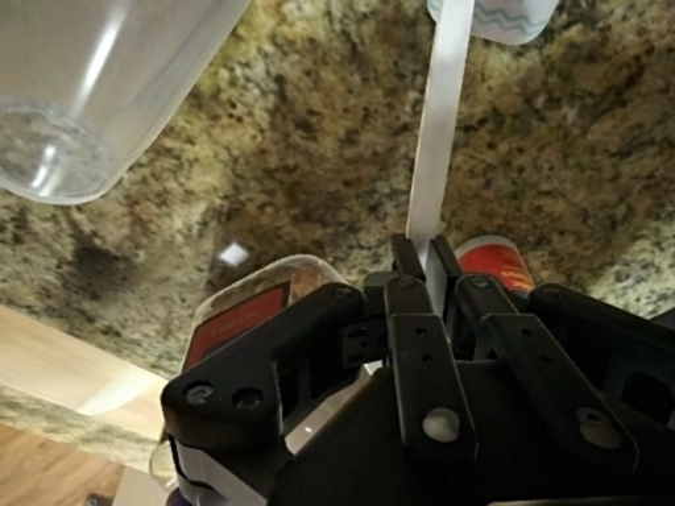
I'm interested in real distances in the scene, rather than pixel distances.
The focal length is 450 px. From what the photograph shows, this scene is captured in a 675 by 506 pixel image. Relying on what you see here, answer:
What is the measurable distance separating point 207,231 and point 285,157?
0.083 meters

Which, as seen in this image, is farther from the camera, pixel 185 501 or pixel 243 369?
pixel 185 501

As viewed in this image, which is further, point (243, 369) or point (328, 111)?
point (328, 111)

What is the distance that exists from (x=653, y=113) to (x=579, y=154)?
0.139 feet

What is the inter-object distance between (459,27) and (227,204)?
214 millimetres

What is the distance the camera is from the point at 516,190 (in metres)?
0.295

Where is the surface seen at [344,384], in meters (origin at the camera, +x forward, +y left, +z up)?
(0.125, -0.002, -0.036)

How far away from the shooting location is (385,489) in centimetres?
7.1

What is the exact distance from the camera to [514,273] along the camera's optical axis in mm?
289

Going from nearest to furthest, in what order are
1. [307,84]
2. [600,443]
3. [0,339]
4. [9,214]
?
[600,443] → [307,84] → [9,214] → [0,339]

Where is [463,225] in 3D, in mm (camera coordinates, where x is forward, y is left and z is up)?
(314, -87, 19)

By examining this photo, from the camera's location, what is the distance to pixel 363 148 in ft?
0.902

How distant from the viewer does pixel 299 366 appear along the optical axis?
0.107 m

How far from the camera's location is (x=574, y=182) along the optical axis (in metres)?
0.291

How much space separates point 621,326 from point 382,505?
0.076 meters

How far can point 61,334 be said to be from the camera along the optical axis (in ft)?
1.733

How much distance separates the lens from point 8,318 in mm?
510
